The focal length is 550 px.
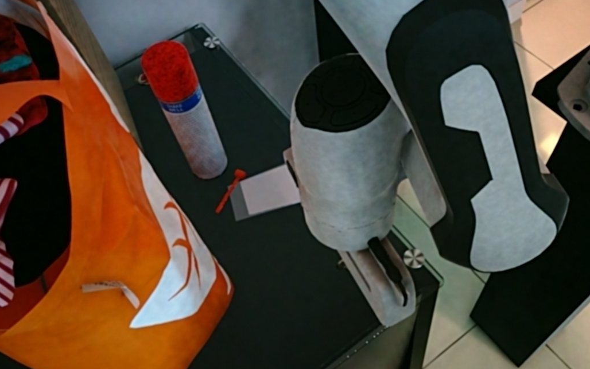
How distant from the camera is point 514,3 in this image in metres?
1.557

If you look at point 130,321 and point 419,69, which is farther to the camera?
point 130,321

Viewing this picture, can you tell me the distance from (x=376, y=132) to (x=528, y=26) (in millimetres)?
1451

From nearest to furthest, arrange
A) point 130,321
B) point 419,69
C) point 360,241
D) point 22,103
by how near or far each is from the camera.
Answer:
1. point 419,69
2. point 22,103
3. point 130,321
4. point 360,241

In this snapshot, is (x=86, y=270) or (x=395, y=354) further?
(x=395, y=354)

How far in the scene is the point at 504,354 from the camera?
111.8 centimetres

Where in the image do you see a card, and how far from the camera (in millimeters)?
(257, 198), 719 millimeters

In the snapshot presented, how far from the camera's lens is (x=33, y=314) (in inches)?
13.40

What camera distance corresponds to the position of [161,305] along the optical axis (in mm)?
474

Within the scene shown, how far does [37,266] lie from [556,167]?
1.903 ft

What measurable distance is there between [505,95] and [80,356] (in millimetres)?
385

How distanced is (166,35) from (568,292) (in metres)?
0.753

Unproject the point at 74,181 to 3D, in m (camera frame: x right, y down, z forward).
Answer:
(-0.147, -0.002, 0.372)

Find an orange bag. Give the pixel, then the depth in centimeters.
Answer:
(121, 272), 41.3 centimeters

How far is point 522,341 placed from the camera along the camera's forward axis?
3.325ft

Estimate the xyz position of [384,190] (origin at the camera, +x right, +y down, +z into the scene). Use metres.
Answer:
(0.072, 0.005, 0.438)

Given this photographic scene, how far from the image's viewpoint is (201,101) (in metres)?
0.639

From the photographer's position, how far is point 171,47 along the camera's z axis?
0.596 meters

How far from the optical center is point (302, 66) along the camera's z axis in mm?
1192
